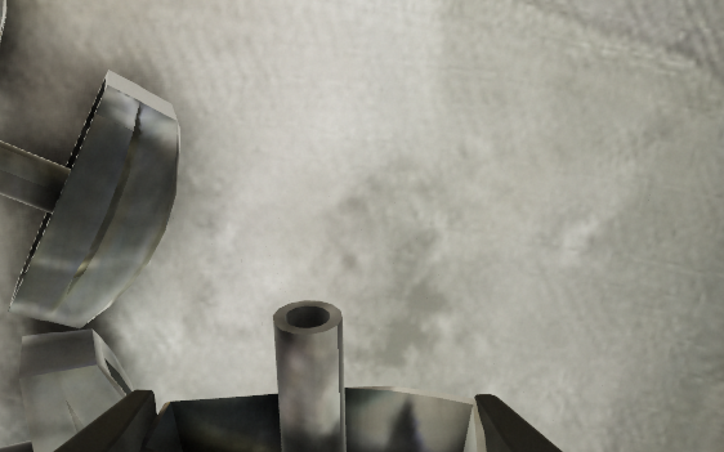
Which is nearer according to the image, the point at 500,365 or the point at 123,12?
the point at 123,12

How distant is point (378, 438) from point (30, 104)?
0.100m

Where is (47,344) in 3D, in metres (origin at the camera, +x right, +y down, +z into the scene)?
(-0.061, 0.023, 0.145)

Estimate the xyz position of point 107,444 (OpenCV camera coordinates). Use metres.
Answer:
(-0.030, 0.026, 0.088)

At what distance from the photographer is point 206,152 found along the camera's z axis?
0.534ft

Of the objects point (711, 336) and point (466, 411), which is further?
point (711, 336)

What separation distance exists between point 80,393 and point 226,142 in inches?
2.35

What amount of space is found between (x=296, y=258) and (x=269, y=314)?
1.4cm

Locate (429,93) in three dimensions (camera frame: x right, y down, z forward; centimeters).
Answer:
(1.4, -2.9, 16.6)

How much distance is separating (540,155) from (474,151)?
0.014 meters

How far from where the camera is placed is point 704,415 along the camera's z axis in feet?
0.578

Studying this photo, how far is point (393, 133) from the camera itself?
0.548 feet

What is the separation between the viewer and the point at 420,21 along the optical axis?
0.164 metres

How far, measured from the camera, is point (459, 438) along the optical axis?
11.3cm

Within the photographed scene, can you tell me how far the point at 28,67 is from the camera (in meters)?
0.154

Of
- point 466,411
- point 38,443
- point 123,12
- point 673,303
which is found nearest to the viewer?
point 466,411

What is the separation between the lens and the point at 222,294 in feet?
0.547

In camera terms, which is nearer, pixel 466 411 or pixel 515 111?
pixel 466 411

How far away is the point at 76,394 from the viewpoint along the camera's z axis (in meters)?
0.137

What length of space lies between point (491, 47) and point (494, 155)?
2.3cm

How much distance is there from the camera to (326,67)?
0.536 feet

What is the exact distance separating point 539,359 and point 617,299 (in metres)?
0.022

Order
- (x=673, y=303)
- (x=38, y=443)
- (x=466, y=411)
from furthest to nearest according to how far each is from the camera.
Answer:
(x=673, y=303), (x=38, y=443), (x=466, y=411)
